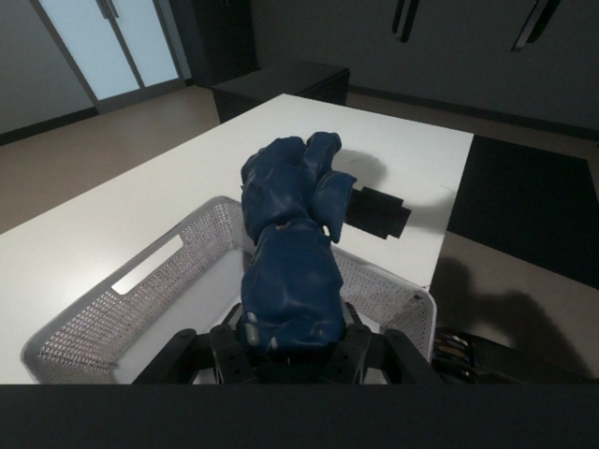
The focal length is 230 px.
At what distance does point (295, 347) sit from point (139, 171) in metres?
0.732

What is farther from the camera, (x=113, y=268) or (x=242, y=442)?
(x=113, y=268)

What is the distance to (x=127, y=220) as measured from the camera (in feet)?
1.723

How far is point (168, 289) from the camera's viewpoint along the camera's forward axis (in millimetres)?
371

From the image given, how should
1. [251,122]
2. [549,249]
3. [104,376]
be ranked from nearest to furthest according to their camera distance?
[104,376] → [251,122] → [549,249]

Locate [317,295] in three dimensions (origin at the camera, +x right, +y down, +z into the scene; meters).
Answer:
(0.011, 0.044, 0.143)

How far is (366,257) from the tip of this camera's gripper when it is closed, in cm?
30.0

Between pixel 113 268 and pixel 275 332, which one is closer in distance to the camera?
pixel 275 332

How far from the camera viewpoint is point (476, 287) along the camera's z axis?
1.221 metres

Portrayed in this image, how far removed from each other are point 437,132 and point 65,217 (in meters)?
1.097

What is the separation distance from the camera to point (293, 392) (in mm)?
22

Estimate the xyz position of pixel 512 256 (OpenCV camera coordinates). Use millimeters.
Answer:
(1244, 189, 1352)

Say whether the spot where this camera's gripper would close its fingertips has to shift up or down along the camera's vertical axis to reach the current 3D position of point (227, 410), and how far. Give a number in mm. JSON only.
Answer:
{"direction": "up", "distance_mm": 47}

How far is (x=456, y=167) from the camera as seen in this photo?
65.3cm

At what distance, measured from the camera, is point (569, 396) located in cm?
2.2

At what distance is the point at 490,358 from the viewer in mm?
506

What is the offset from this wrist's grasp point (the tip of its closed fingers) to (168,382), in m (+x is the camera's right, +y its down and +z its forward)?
(-0.055, 0.007, -0.074)

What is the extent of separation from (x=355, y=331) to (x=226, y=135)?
2.711ft

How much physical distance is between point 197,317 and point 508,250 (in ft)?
5.680

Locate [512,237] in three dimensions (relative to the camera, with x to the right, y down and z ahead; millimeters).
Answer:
(1330, 79, 1446)

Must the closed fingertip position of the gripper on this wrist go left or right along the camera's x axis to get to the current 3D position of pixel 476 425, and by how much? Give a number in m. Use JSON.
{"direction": "right", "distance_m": 0.019}

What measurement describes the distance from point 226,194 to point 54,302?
367mm

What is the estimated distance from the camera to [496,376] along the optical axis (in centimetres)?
48.9

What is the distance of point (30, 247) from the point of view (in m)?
0.474

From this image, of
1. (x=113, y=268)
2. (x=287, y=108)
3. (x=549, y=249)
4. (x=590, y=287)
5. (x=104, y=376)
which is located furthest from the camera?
(x=549, y=249)

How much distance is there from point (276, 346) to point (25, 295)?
0.542 m

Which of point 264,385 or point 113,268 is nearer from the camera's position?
point 264,385
